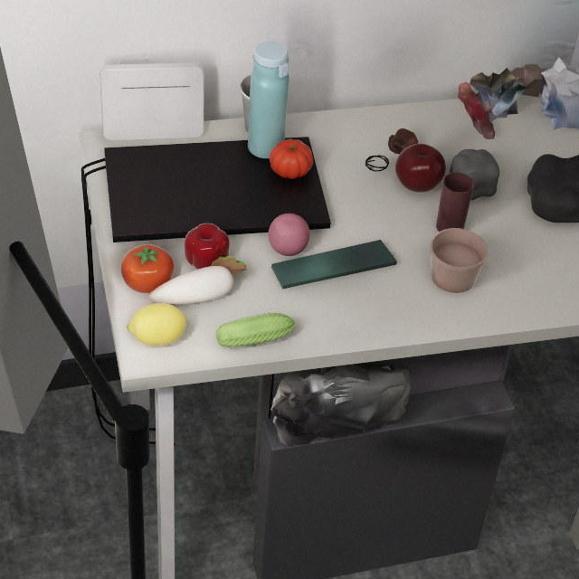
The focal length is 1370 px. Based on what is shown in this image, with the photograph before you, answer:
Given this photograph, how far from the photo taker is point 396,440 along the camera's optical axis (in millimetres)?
2415

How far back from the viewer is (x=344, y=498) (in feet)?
8.209

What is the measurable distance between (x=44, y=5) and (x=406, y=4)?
65.6 cm

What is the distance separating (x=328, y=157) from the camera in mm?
2448

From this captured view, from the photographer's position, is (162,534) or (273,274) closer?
(273,274)

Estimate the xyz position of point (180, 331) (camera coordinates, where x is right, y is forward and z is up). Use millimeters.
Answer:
(-166, 2086, -64)

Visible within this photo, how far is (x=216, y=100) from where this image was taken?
255.1cm

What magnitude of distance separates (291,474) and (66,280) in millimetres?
682

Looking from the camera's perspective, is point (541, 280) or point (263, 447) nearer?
point (541, 280)

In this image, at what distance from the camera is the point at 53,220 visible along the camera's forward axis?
8.719 feet

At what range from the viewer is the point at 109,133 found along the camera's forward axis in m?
2.432

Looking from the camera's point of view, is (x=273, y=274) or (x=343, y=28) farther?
(x=343, y=28)

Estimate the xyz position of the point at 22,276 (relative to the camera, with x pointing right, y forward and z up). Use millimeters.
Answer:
(-292, 1499, 14)

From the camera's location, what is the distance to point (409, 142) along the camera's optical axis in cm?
245.3

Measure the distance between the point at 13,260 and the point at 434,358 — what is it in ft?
3.581

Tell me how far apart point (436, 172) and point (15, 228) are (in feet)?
3.458

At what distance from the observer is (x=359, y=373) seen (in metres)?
2.312
